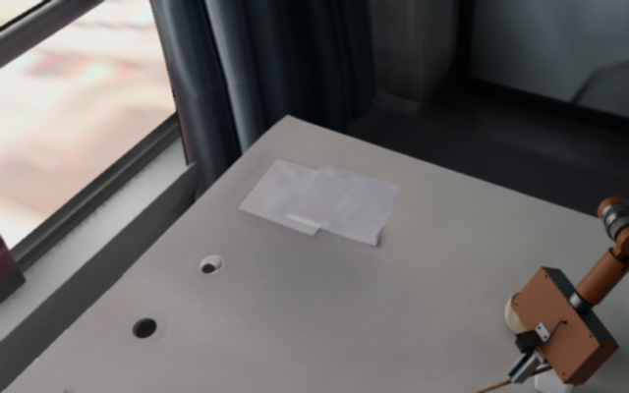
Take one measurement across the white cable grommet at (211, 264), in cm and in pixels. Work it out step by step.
Physical span ≈ 5.3 cm
Opposite edges: (199, 264), (223, 264)
Span in pixels = 223 - 199 = 24 px
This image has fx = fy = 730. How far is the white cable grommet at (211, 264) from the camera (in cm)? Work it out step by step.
Depth = focal length × physical span / span in pixels = 730 × 5.3 / 24 = 161.2 cm
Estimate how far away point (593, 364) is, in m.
1.051
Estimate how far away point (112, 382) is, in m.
1.370
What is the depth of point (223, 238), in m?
1.619
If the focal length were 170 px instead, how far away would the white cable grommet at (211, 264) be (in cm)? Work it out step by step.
Depth = focal length × physical span / span in pixels = 170 × 5.3 / 24 = 37.5 cm
